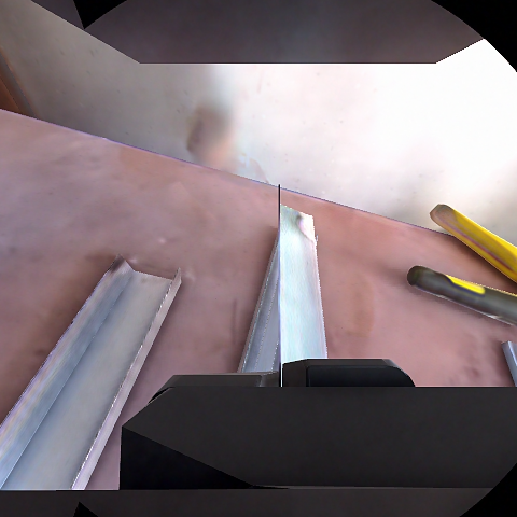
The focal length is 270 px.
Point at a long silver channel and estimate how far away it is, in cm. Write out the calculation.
Pixel: (80, 418)
Endpoints: (44, 362), (119, 414)
Size in pixels = √((119 − 44)² + (414 − 362)²) = 91 px
Real size ≈ 5.2 cm
Depth = focal length × real size ÷ size in pixels = 270 × 5.2 ÷ 91 = 15.4 cm
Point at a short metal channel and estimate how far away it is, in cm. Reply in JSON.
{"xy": [293, 318], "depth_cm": 15.3}
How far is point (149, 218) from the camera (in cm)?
25.6
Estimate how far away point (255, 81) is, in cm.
80.9
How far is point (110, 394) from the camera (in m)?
0.17
